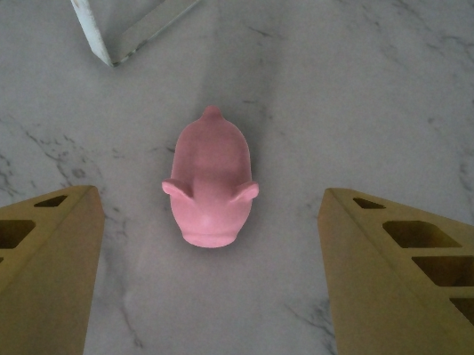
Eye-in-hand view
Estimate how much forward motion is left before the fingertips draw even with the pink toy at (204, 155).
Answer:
about 33 mm
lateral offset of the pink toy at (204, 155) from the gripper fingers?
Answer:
left by 3 mm
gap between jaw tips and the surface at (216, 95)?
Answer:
about 84 mm
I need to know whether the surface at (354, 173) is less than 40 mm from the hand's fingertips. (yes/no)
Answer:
no
